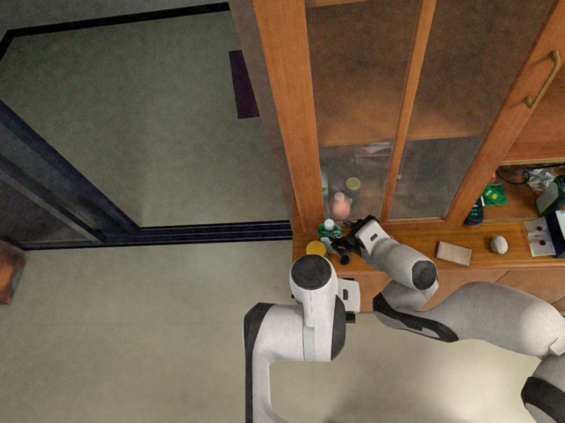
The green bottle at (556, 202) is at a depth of 1.161 m.
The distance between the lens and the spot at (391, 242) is 0.918 m.
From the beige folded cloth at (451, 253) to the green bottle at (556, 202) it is 0.349 m.
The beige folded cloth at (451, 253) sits 1.245 m from the camera.
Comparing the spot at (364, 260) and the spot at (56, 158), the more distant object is the spot at (56, 158).
